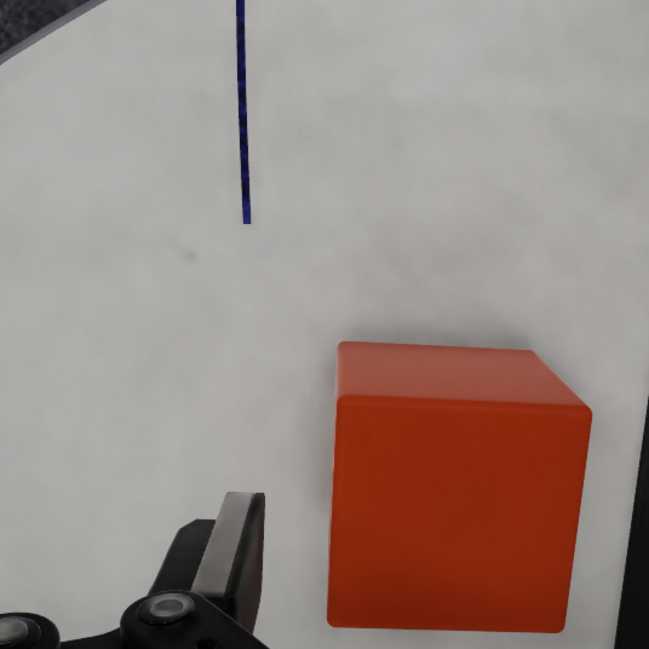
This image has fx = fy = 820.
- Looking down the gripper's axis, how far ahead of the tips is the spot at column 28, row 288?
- ~1.8 inches
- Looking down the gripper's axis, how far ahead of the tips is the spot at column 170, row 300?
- ~1.8 inches
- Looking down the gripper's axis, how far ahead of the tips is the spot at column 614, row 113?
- ~1.9 inches
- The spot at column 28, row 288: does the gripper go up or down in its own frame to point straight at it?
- up
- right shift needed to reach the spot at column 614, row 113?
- yes
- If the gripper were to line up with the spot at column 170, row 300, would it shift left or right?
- left
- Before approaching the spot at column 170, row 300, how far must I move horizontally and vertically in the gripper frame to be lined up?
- 2.8 inches to the left / 1.4 inches up
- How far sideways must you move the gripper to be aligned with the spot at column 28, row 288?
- 4.1 inches to the left
